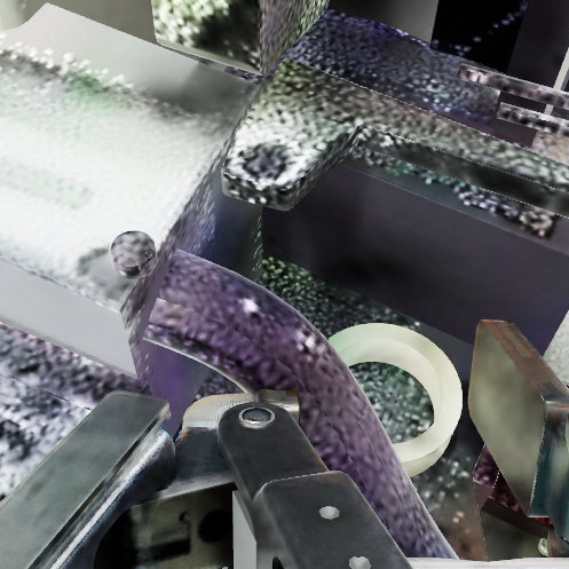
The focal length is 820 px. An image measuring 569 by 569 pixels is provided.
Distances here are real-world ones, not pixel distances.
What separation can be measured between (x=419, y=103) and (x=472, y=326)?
0.051 meters

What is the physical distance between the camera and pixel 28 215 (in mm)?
135

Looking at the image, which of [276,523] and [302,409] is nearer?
[276,523]

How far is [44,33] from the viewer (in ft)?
0.531

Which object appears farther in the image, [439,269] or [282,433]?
[439,269]

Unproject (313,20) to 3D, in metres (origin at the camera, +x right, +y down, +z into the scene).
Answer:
(0.005, -0.049, 0.151)

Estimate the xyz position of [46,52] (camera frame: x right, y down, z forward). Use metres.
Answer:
(-0.047, -0.046, 0.159)

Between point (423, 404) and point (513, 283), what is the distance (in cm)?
3.4

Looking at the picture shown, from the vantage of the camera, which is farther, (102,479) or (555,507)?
(555,507)

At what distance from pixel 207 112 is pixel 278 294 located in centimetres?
6.2

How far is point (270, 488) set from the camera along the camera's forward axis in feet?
0.323

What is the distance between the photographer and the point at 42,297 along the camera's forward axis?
0.440ft

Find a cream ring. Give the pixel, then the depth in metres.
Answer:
[417, 460], 0.165 metres

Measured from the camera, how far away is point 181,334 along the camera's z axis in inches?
5.21

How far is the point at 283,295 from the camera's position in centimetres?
19.9

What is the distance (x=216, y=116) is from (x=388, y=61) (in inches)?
2.21

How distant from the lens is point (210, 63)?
8.99 inches

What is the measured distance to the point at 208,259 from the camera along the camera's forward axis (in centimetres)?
15.9
